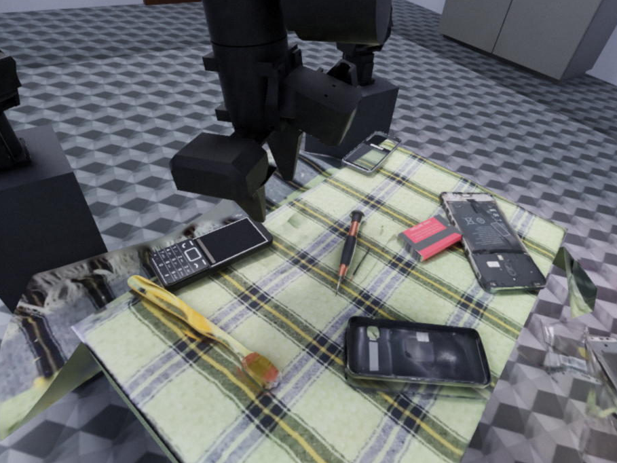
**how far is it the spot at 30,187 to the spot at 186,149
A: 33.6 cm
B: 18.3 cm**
A

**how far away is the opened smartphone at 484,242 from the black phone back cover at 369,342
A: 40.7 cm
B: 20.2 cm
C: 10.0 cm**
B

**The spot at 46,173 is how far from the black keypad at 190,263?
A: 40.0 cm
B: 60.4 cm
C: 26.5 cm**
C

